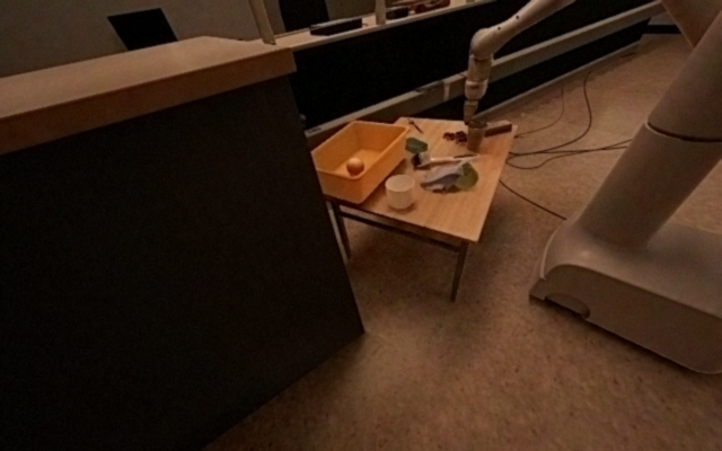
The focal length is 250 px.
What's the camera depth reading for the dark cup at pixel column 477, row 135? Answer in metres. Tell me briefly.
Looks like 0.973 meters.
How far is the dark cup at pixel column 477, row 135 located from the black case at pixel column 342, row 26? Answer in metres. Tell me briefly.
Roughly 0.879 meters in a straight line.
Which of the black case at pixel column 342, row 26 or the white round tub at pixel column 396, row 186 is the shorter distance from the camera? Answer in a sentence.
The white round tub is in front.
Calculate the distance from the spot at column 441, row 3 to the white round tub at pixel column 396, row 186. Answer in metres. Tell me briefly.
Around 1.324 meters, point to point.
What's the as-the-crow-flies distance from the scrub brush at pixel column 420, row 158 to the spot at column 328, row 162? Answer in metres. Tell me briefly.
Approximately 0.372 meters.
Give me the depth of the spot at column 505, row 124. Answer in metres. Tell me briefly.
1.089 meters or so.
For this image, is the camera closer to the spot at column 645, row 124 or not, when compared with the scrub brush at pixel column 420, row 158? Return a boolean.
true
